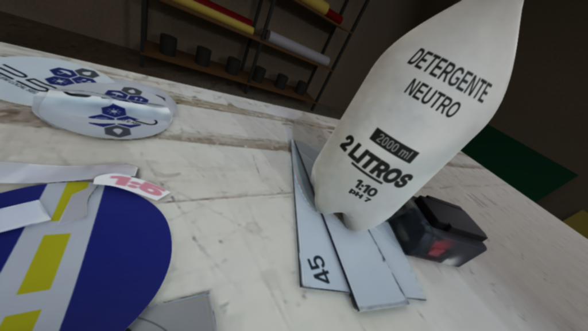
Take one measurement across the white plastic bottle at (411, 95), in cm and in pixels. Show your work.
Real size ≈ 10.8 cm
Edges: (377, 59), (462, 148)
Size in the image = √((462 − 377)² + (148 − 59)²) = 123 px
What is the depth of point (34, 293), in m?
0.123
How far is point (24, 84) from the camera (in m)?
0.238
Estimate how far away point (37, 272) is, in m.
0.130
